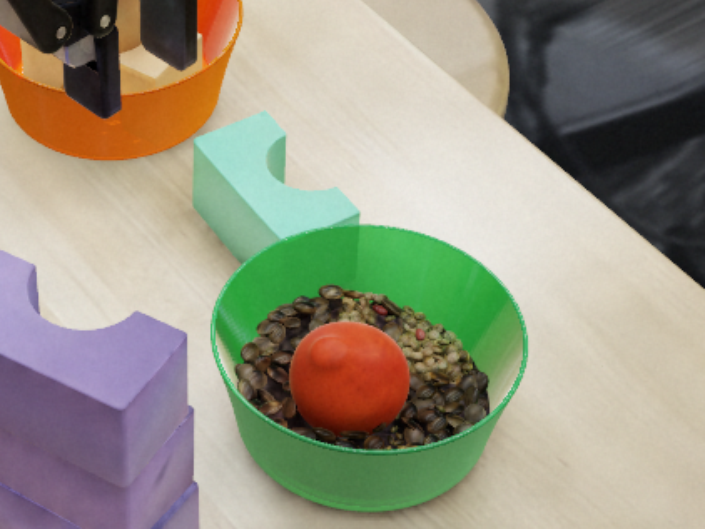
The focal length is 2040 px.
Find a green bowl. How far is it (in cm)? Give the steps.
Location: (458, 287)
Endpoints: (220, 292), (492, 428)
Apparent size = √((492 − 220)² + (428 − 292)²) = 304 px
Physical size ≈ 12.0 cm
Depth = focal length × physical size / apparent size = 2040 × 12.0 / 304 = 80.5 cm
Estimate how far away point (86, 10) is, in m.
0.64
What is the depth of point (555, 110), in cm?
247.2
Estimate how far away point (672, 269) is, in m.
0.86
